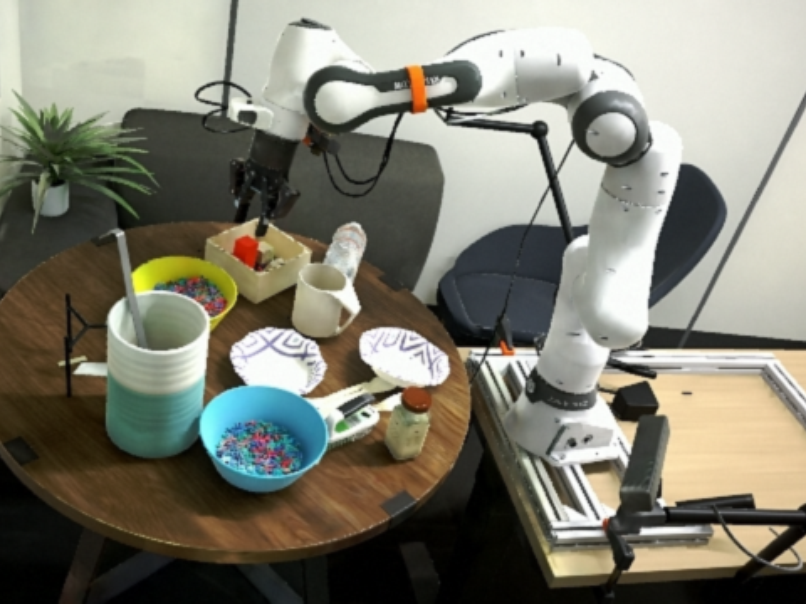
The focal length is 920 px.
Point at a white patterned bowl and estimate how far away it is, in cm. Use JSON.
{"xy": [390, 361], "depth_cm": 151.0}
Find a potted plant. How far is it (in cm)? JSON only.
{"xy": [74, 148], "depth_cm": 238.4}
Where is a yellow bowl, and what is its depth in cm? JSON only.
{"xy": [168, 269], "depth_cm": 153.9}
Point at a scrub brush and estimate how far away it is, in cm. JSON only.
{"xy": [346, 423], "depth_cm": 134.3}
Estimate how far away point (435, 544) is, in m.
2.54
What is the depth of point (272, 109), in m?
1.44
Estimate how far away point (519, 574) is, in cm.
250.4
